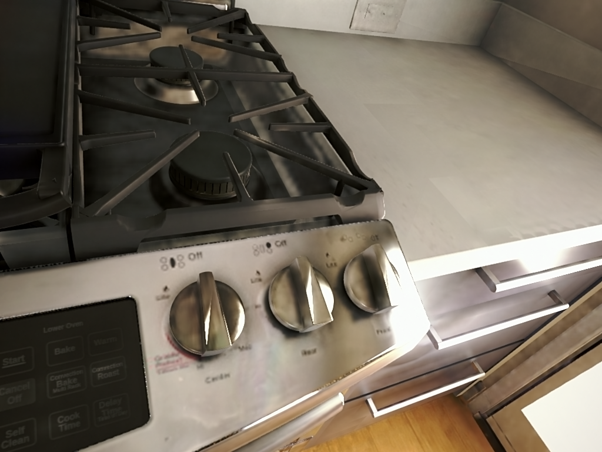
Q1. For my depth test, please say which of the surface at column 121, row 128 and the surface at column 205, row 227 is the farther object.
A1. The surface at column 121, row 128

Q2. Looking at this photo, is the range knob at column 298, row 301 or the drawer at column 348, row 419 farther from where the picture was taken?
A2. The drawer

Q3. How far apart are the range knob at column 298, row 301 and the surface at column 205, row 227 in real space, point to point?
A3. 9.6 cm

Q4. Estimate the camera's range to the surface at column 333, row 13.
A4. 81.5 cm

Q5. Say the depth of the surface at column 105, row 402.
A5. 24.0 cm

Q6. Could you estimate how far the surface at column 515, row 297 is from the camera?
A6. 70.5 cm

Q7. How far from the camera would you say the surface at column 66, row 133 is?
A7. 29.0 cm

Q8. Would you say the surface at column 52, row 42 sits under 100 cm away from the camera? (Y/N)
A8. Y

